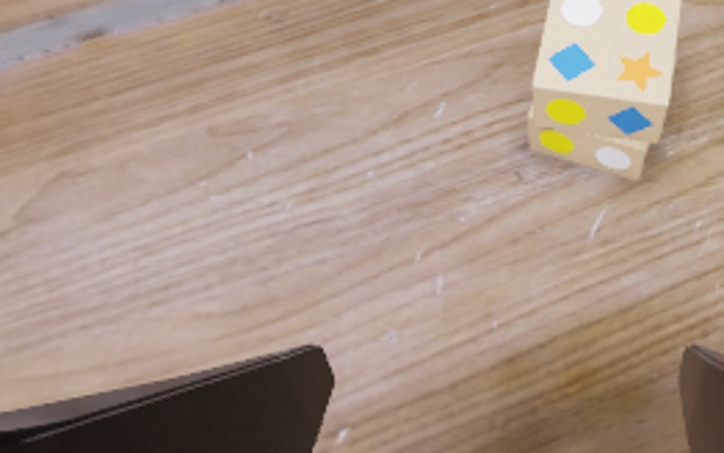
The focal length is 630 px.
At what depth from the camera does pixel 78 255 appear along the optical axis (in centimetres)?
30.1

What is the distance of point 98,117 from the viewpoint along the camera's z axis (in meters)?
0.331

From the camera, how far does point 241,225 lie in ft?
0.945

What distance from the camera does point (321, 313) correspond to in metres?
0.261

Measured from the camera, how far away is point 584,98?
218 millimetres

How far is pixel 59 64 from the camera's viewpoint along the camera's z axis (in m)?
0.350

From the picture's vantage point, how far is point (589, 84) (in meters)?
0.216

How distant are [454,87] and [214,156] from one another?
0.107 metres

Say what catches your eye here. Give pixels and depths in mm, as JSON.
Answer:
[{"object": "puzzle cube", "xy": [595, 64], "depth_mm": 219}]

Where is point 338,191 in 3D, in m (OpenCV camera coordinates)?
(-0.005, -0.013, 0.283)

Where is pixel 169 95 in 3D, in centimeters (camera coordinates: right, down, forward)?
(-7.5, -5.6, 32.8)

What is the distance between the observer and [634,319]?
223 millimetres
